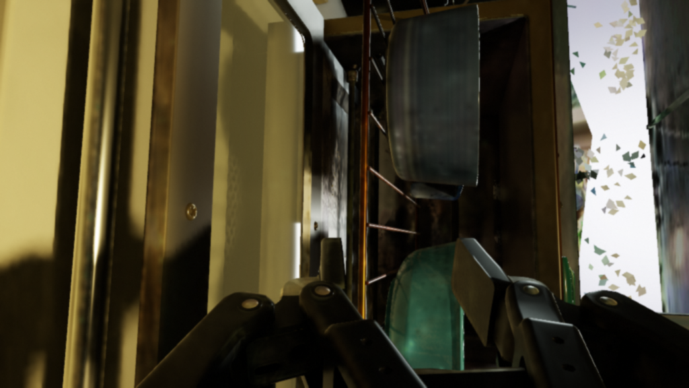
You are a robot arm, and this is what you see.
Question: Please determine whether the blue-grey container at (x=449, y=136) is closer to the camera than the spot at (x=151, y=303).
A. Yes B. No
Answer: B

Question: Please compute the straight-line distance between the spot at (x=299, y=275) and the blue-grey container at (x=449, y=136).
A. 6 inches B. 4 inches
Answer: A

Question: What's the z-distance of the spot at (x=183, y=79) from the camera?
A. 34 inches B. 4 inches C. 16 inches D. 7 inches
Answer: D

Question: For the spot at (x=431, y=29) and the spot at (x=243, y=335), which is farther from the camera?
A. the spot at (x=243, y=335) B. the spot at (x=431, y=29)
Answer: B

